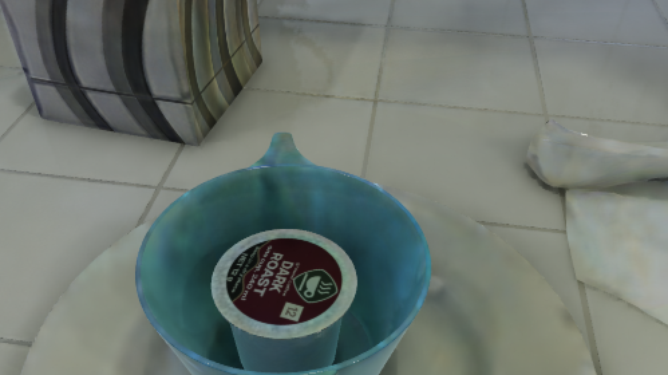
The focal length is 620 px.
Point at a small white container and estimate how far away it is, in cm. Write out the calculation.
Location: (291, 275)
Edge pixels: (214, 301), (351, 301)
Span in pixels = 351 − 214 = 137 px
Physical span ≈ 4.6 cm
Depth = focal length × physical span / span in pixels = 620 × 4.6 / 137 = 20.8 cm
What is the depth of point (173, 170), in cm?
35.9
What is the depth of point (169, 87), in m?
0.350
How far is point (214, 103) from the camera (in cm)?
38.4
